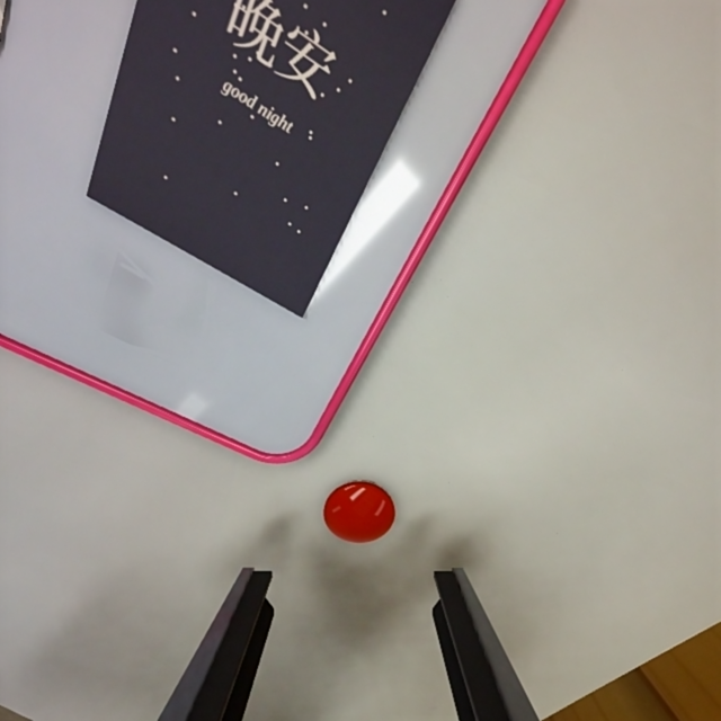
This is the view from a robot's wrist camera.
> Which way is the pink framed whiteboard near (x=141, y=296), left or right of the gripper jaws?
Left
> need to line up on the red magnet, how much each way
Left: 0.1 cm, up: 1.7 cm
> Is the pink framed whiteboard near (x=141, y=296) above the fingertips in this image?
Yes
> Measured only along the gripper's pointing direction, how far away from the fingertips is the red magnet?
2.5 cm
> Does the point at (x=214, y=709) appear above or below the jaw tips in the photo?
Below
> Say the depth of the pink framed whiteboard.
10.9 cm
